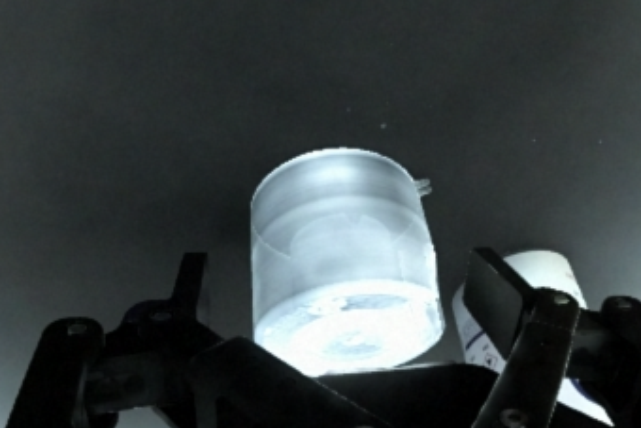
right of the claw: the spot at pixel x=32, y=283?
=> no
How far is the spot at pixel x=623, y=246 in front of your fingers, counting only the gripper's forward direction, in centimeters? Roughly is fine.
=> 2 centimeters
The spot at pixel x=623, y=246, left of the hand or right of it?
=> right
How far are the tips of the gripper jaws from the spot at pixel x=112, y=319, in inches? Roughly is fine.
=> 5 inches
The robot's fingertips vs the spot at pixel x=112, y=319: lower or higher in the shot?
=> higher
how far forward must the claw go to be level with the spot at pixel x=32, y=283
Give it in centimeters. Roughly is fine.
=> 3 centimeters
